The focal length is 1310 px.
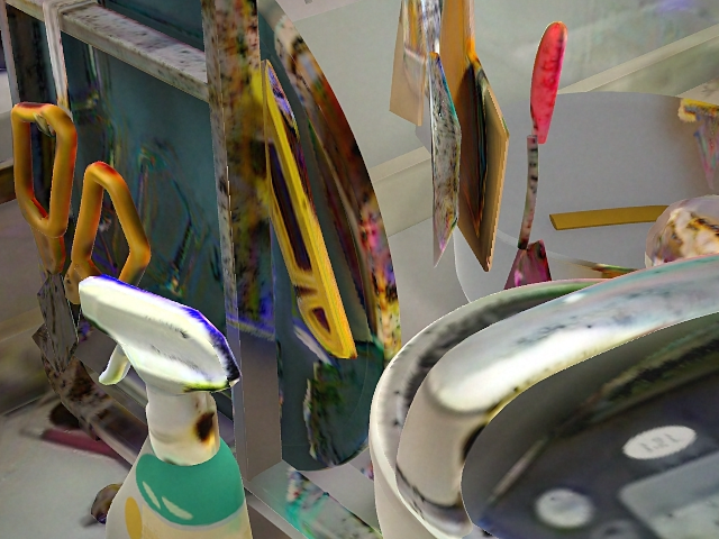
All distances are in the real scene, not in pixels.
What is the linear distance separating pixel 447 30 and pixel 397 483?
1.138ft

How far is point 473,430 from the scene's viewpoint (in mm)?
343

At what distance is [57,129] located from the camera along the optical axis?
2.158 ft

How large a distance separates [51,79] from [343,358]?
0.236 meters

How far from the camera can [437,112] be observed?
2.021 ft

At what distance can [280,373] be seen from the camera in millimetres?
678

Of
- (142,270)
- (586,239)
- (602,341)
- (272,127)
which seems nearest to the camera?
(602,341)

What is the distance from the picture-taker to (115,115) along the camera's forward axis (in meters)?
0.702

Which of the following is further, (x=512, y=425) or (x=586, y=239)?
(x=586, y=239)

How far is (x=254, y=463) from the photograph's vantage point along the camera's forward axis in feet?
2.184

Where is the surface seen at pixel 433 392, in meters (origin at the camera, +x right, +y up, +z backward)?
(0.020, -0.033, -0.355)

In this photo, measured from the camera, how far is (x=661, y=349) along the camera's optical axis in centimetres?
42.9

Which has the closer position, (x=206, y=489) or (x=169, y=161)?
(x=206, y=489)

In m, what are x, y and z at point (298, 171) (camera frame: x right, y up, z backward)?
(-0.027, 0.044, -0.581)

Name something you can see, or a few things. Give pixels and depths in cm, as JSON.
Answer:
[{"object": "speckled grey utensil", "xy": [447, 140], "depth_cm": 61.7}, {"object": "red handled utensil", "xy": [542, 99], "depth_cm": 67.4}, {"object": "yellow slotted utensil", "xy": [281, 181], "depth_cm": 59.3}, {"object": "orange handled scissors", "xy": [56, 299], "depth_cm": 74.3}]

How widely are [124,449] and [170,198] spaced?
0.558 ft

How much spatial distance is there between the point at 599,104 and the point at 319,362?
458 millimetres

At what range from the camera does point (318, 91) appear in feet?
1.863
